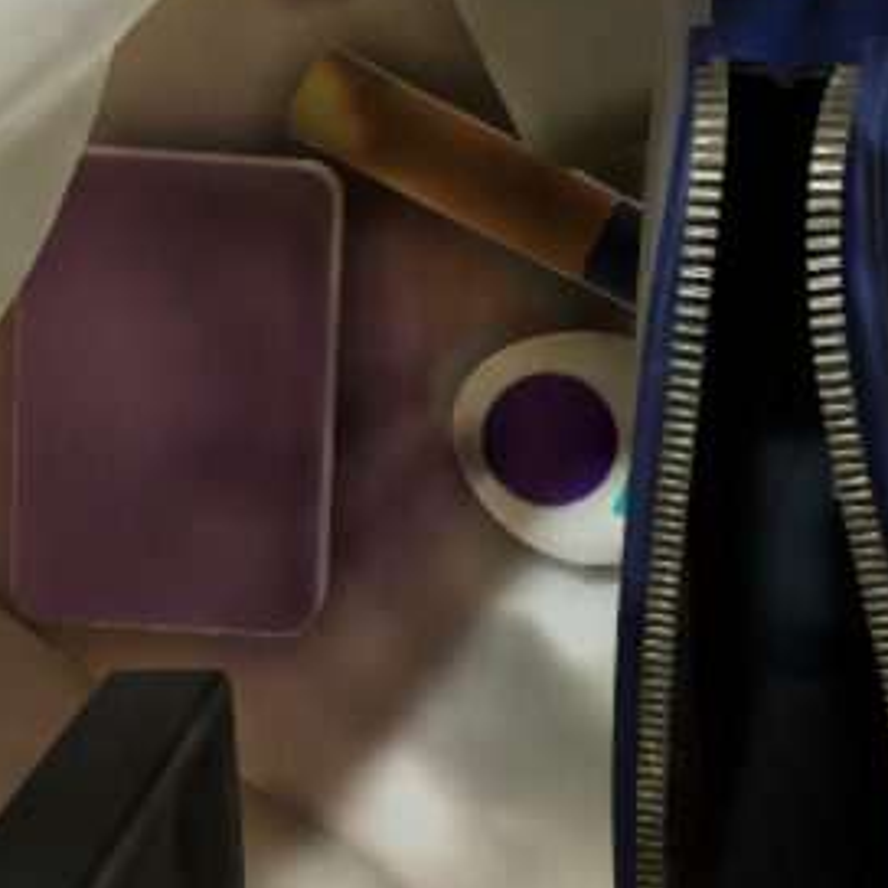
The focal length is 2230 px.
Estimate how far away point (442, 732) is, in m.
0.387
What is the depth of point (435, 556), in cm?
38.2
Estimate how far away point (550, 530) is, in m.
0.363
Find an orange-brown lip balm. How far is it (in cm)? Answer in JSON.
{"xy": [452, 164], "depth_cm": 35.6}
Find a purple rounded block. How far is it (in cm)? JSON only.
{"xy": [220, 416], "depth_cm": 35.7}
